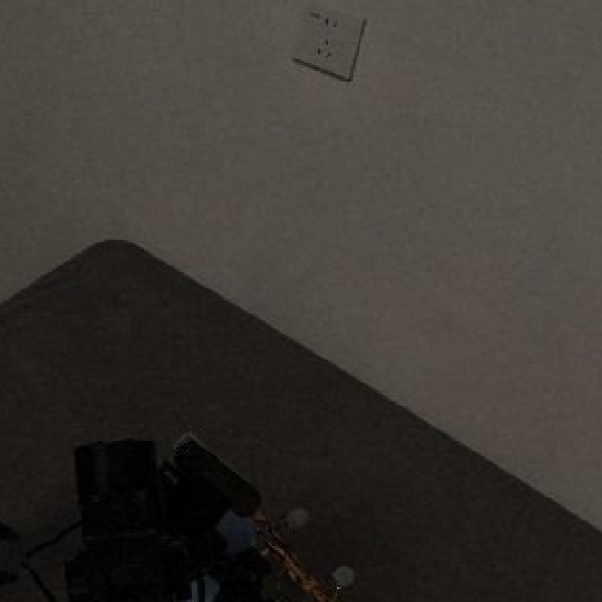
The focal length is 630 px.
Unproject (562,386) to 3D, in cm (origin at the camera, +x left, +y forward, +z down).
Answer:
(-35.5, 79.5, 10.8)

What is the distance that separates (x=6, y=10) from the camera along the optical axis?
1.111m

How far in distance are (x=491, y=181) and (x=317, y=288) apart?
35.1 cm

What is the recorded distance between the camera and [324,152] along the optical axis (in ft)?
2.807

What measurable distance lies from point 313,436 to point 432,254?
1.057ft

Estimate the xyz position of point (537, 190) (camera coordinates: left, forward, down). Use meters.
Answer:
(-0.272, 0.698, -0.138)

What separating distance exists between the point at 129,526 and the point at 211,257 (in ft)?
2.464

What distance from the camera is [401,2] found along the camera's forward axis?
688 millimetres

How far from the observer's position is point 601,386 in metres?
0.757

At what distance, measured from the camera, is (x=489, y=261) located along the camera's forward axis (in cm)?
78.1

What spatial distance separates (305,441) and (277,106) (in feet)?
1.602

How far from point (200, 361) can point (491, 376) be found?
458mm

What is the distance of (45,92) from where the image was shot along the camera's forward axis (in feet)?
3.800

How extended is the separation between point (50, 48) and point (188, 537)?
1.010m

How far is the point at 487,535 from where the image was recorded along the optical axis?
0.823 meters

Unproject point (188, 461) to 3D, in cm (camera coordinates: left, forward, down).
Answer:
(8.9, 47.4, 12.2)

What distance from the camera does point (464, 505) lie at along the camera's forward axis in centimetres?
86.0

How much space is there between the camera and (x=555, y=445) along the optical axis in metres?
0.846
